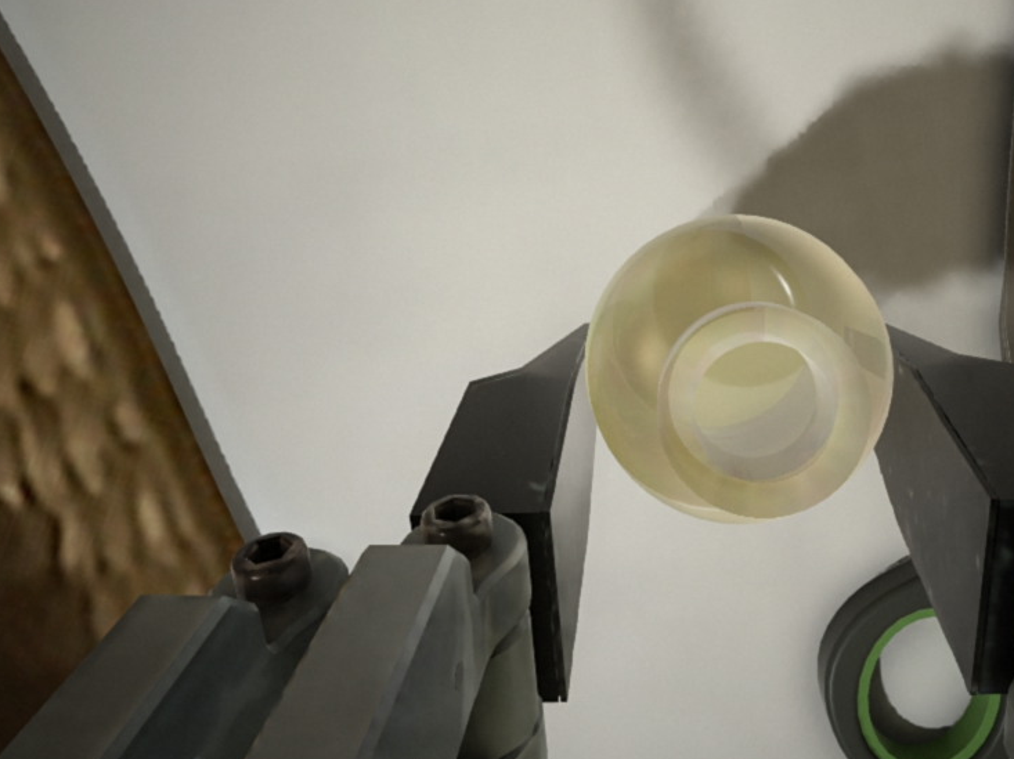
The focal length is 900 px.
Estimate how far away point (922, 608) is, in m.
0.171
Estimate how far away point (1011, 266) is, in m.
0.172
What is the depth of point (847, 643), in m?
0.172
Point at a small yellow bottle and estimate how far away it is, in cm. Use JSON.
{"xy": [690, 344], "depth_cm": 7.6}
